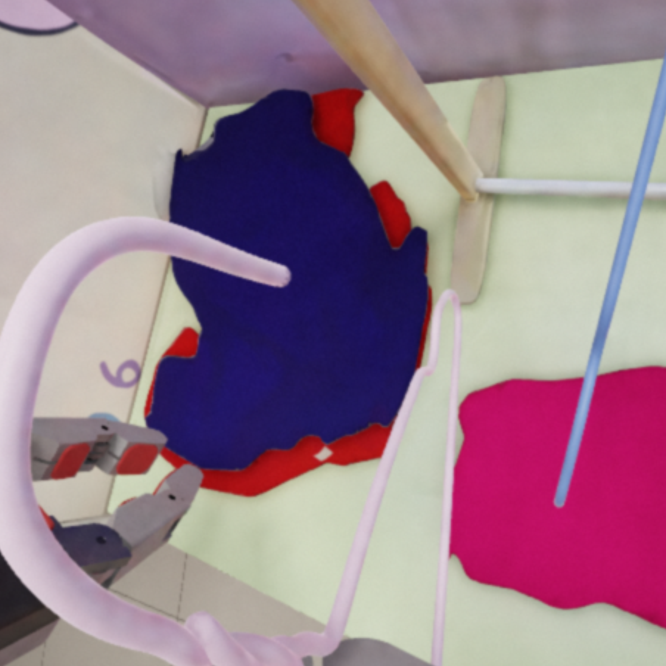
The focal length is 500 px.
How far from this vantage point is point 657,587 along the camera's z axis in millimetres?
390

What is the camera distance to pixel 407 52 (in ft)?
1.944

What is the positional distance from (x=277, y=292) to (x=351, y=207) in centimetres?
12.6

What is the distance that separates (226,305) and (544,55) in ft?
1.372

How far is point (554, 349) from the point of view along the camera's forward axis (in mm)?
475

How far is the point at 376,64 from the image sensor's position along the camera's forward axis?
0.961 ft

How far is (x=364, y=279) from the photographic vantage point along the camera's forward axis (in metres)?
0.540

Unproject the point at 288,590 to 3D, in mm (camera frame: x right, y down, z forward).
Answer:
(-50, 287, 537)

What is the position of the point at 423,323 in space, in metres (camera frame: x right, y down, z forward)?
(0.089, -0.008, 0.514)

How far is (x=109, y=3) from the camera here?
580 mm

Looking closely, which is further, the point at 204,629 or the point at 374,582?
the point at 374,582

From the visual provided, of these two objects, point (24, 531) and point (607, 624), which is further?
point (607, 624)

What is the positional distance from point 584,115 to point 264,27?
38.6 centimetres

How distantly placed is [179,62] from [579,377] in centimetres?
63.3

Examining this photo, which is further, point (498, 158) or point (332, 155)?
point (332, 155)

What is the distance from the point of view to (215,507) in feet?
1.964

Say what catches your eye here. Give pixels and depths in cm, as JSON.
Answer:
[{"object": "blue wire hanger", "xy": [618, 271], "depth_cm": 18.2}, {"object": "red cloth", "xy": [242, 485], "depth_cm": 57.6}, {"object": "pink wire hanger", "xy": [2, 476], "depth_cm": 3.9}]

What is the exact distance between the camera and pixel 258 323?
59.0 cm
